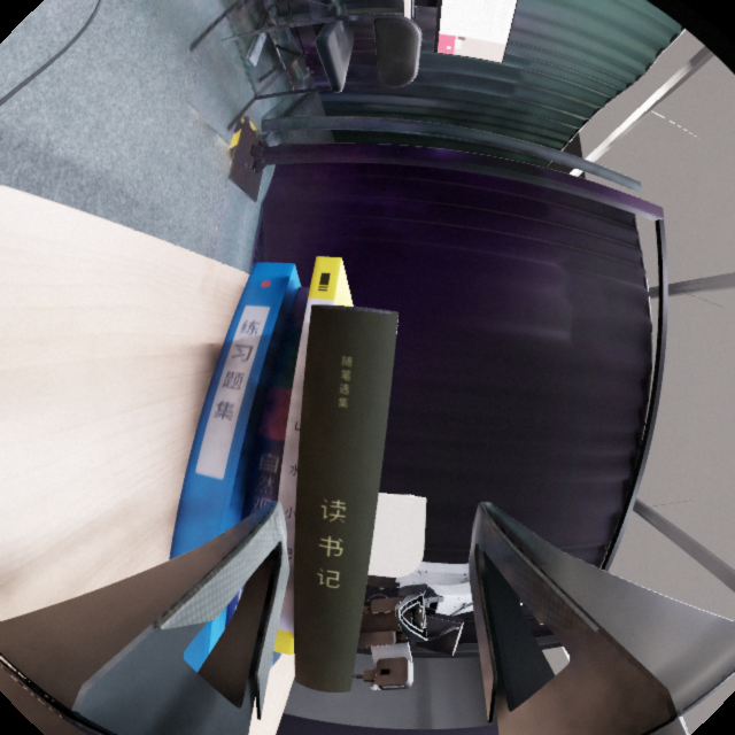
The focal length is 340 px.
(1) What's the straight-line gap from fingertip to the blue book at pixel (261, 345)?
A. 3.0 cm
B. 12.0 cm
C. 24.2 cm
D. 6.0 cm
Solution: B. 12.0 cm
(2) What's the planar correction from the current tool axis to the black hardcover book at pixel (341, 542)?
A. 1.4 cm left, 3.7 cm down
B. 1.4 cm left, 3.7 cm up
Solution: A. 1.4 cm left, 3.7 cm down
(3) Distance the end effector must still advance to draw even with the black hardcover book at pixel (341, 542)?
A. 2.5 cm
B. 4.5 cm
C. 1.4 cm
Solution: A. 2.5 cm
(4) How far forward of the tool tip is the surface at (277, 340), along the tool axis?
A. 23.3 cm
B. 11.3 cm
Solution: B. 11.3 cm
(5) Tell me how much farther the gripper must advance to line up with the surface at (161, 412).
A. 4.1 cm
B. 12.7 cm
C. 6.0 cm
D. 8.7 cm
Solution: A. 4.1 cm
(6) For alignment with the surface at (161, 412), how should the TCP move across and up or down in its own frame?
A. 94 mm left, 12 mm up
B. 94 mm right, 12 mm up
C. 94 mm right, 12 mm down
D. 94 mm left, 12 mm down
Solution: A. 94 mm left, 12 mm up
